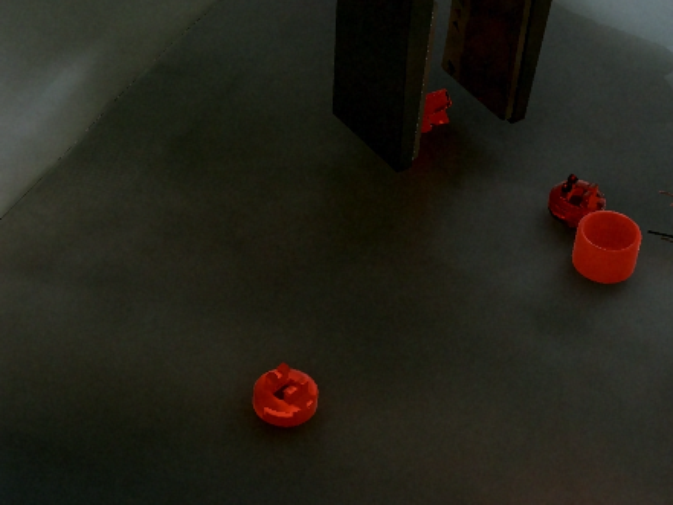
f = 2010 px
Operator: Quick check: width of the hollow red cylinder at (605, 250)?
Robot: about 14 millimeters
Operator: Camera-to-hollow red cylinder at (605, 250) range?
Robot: about 445 millimeters
